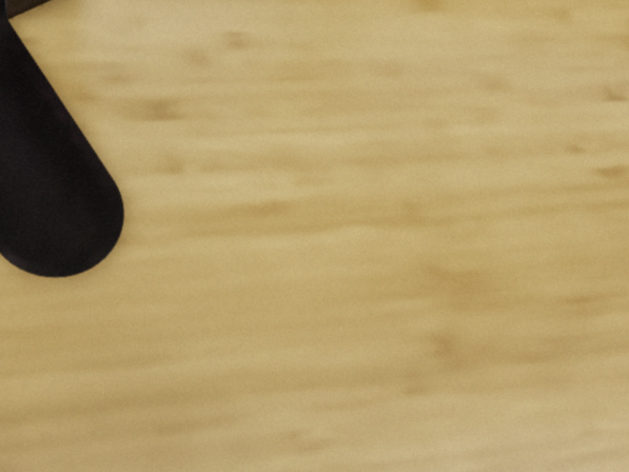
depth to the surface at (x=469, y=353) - 13.9 inches.
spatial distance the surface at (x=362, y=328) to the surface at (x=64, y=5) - 6.9 inches.
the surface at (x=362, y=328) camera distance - 13.6 inches.
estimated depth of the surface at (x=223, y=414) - 12.6 inches.
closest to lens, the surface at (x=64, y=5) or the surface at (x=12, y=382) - The surface at (x=12, y=382).
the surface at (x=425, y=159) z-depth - 14.9 inches.
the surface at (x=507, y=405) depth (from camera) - 13.8 inches.
